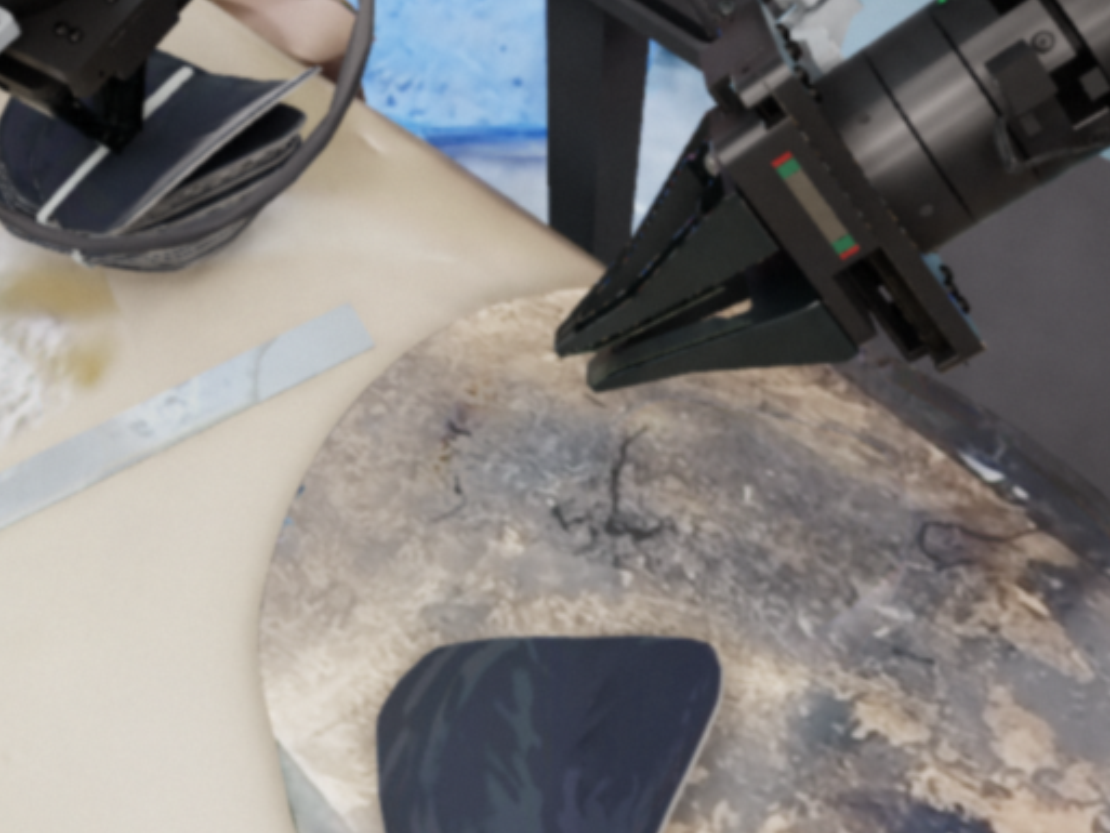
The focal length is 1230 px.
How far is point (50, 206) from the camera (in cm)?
49.5
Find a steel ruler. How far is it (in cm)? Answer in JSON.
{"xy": [163, 422], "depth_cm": 51.1}
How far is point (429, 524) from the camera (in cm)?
46.7
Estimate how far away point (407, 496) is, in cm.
47.3
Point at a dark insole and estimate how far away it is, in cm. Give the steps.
Location: (477, 760)
Opposite edges: (376, 772), (691, 772)
Apparent size = 691 − 376 = 315 px
True size ≈ 10.5 cm
Depth = focal length × true size / apparent size = 1230 × 10.5 / 315 = 41.0 cm
